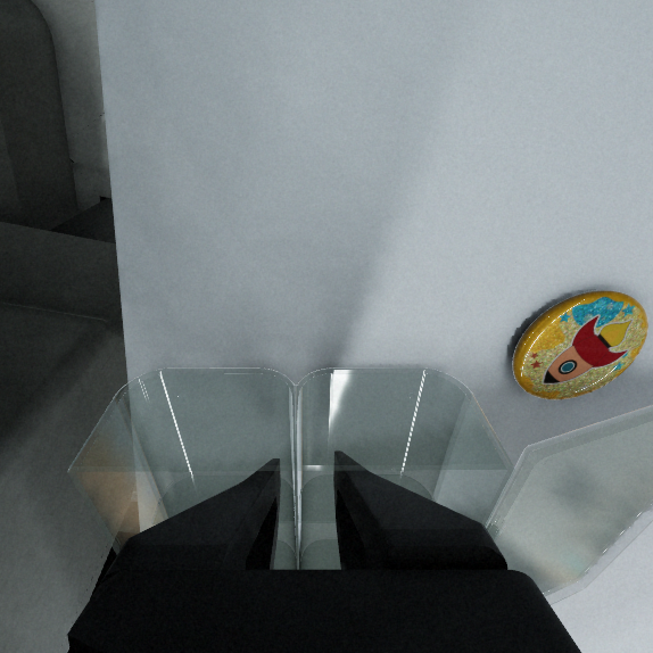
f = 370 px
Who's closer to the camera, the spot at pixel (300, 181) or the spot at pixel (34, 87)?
spot at pixel (300, 181)
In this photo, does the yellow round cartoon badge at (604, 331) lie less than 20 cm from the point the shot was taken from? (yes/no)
yes
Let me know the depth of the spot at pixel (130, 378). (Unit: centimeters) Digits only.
13.0
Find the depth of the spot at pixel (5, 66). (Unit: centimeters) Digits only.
30.7
